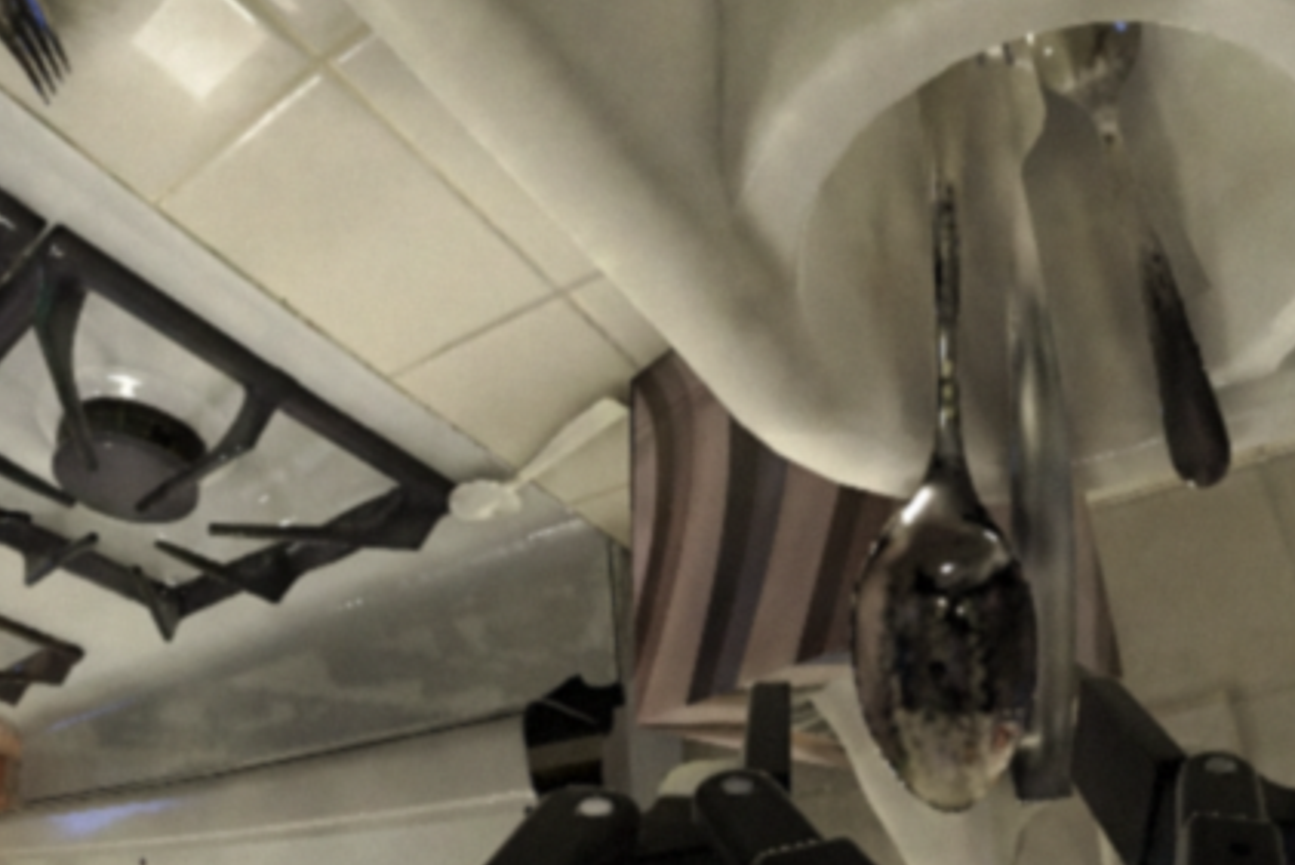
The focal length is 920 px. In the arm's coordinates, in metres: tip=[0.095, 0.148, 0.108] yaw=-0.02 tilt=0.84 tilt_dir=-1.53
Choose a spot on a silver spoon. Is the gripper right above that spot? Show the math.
Silver spoon: pixel (964, 586)
Going straight down, the gripper lands at: (906, 548)
Offset right in the picture: about 0.013 m
Offset up in the picture: about -0.009 m
Picture right, in the arm's axes = (cos(yaw), sin(yaw)) = (cos(-0.02), sin(-0.02)) = (1.000, -0.020)
Picture up, in the arm's axes = (-sin(yaw), cos(yaw)) = (0.020, 1.000)
Move = offset right * picture right + offset up * picture up = 0.013 * (1.000, -0.020) + (-0.009) * (0.020, 1.000) = (0.013, -0.009) m
New position = tip + move = (0.095, 0.148) + (0.013, -0.009) = (0.108, 0.139) m
Distance to move = sqrt(0.013^2 + (-0.009)^2) = 0.016 m
Lined up (within 0.02 m)? 0.016 < 0.02, so yes
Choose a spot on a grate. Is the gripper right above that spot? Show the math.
Grate: pixel (50, 312)
Going straight down, the gripper lands at: (906, 548)
Offset right in the picture: about -0.261 m
Offset up in the picture: about -0.007 m, ignoring height (the point only appears above the landing spot because of the viewpoint)
Picture right, in the arm's axes = (cos(yaw), sin(yaw)) = (cos(-0.02), sin(-0.02)) = (1.000, -0.020)
Picture up, in the arm's axes = (-sin(yaw), cos(yaw)) = (0.020, 1.000)
Move = offset right * picture right + offset up * picture up = -0.261 * (1.000, -0.020) + (-0.007) * (0.020, 1.000) = (-0.261, -0.002) m
New position = tip + move = (0.095, 0.148) + (-0.261, -0.002) = (-0.166, 0.146) m
Distance to move = sqrt((-0.261)^2 + (-0.002)^2) = 0.261 m
Lined up (within 0.02 m)? 0.261 >= 0.02, so no
